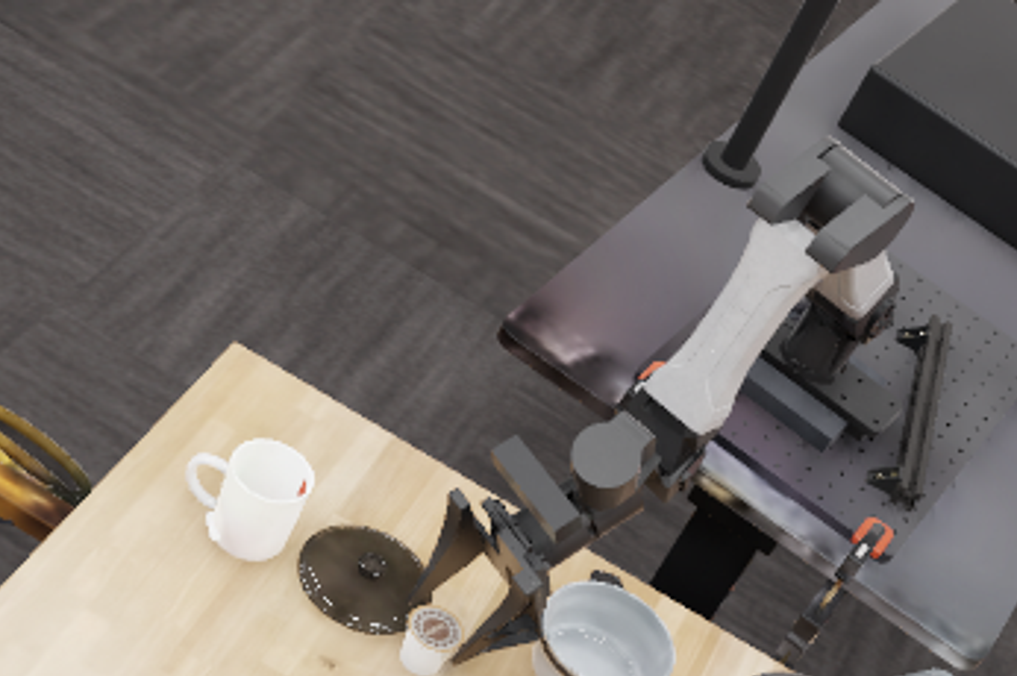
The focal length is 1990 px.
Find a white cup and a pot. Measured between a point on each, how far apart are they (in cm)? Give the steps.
White cup: pixel (254, 509), depth ≈ 167.4 cm
Pot: pixel (606, 656), depth ≈ 180.0 cm
Gap across the image ≈ 33.0 cm
Depth gap = 180.0 - 167.4 = 12.6 cm
Total distance = √(gap across the image² + depth gap²) = √(33.0² + 12.6²) = 35.3 cm
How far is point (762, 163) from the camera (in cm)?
229.7
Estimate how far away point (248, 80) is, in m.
3.430
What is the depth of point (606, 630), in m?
1.809
